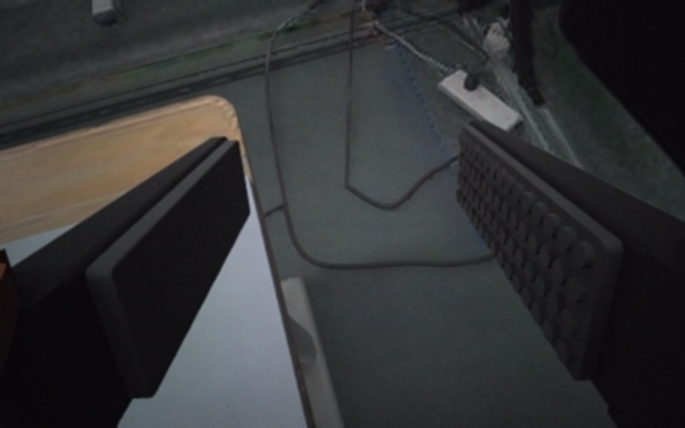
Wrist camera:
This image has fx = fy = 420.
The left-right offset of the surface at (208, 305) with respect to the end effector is 99 mm left.
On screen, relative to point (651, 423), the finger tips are higher.
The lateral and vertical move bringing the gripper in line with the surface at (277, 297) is 50 mm left and 143 mm down.
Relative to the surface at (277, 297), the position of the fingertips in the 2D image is higher.
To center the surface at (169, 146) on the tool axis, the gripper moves 158 mm left and 61 mm down.
